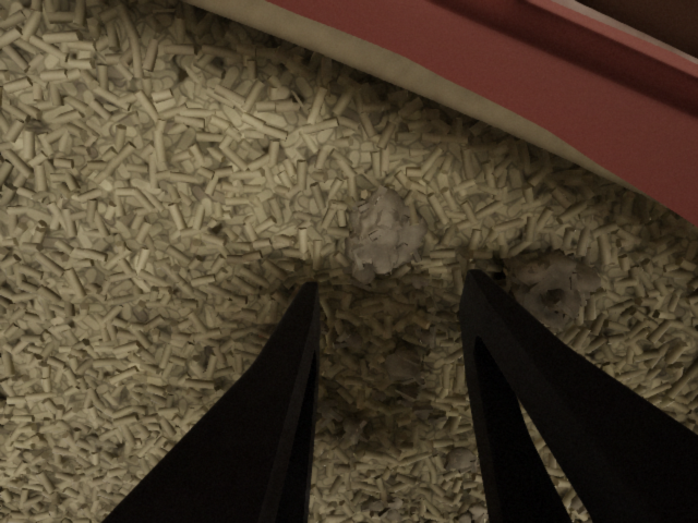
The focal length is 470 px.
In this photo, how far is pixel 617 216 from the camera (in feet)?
0.393

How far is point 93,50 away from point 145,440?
113mm

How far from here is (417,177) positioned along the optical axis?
11.7 cm

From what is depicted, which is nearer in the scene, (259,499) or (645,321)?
(259,499)

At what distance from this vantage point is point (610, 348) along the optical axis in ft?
0.436

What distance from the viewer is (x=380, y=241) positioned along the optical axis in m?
0.114

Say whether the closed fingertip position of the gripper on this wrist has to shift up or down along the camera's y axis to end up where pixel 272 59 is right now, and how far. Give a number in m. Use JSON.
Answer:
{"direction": "up", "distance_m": 0.054}

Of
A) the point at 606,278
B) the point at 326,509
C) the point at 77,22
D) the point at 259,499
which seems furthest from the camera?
the point at 326,509

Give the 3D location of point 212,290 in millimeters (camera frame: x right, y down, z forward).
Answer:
(-37, 8, 128)

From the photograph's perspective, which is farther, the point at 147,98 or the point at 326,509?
the point at 326,509

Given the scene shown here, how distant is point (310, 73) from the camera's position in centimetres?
10.9

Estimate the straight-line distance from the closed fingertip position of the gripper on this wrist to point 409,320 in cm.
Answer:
2.2

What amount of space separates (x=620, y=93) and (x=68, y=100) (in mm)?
122

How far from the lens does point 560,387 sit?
0.210 ft

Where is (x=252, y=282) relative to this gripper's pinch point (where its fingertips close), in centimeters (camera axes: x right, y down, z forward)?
(-3.6, -0.2, 1.8)

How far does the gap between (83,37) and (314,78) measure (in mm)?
54

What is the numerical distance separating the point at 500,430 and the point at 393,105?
76 mm

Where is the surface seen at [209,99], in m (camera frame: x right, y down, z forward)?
(-0.033, -0.039, 0.112)

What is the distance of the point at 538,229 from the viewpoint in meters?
0.120

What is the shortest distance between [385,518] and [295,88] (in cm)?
13.9

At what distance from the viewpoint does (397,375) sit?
0.132 metres

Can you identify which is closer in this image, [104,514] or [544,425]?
[544,425]

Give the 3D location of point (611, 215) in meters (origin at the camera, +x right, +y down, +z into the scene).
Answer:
(0.067, -0.012, 0.120)

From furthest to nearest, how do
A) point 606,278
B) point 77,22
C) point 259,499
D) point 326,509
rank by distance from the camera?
point 326,509
point 606,278
point 77,22
point 259,499

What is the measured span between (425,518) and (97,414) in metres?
0.111

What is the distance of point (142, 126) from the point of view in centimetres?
11.5

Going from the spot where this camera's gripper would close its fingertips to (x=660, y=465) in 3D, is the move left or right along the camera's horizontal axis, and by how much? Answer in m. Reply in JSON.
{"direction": "right", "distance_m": 0.024}
